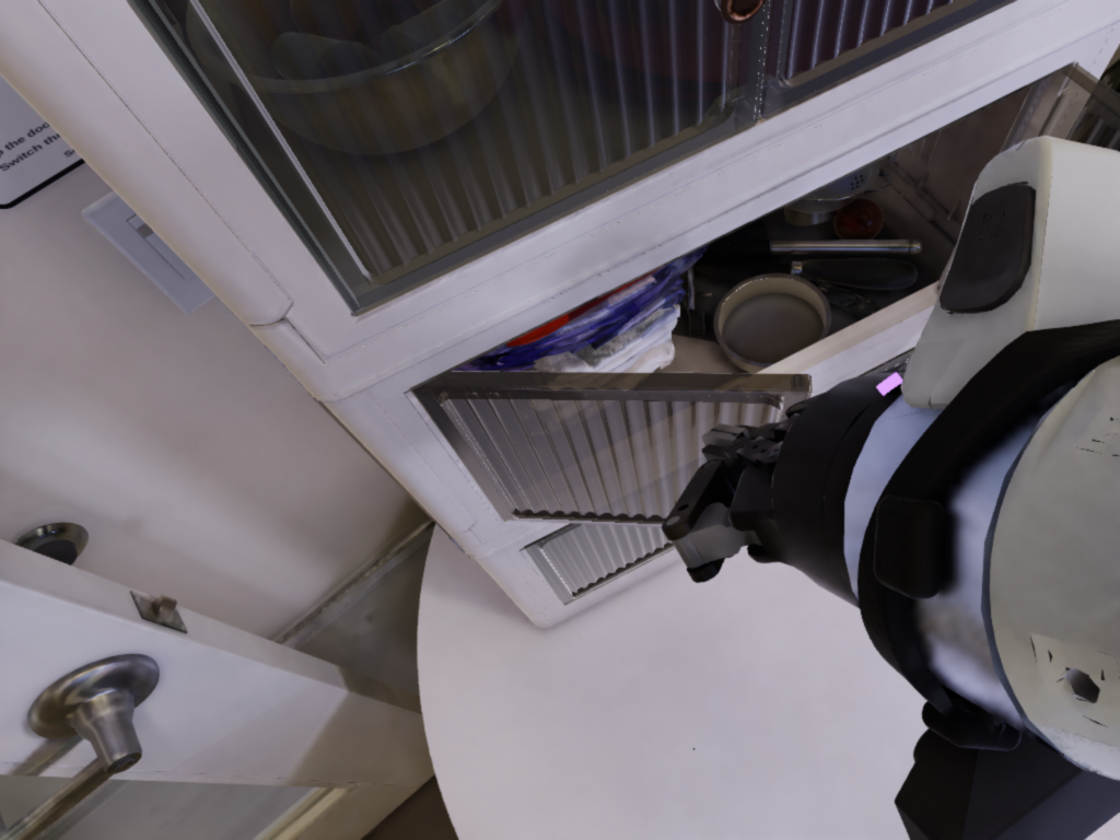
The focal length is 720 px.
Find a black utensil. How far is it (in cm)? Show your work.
Location: (890, 273)
Endpoints: (695, 268), (916, 274)
Span in pixels = sqrt((916 - 695)^2 + (274 - 268)^2) = 221 px
Physical span ≈ 18.0 cm
Distance from the camera = focal length * physical span / span in pixels = 720 * 18.0 / 221 = 58.6 cm
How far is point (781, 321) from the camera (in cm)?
60.9
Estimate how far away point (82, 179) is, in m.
0.477
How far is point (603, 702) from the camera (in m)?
0.763
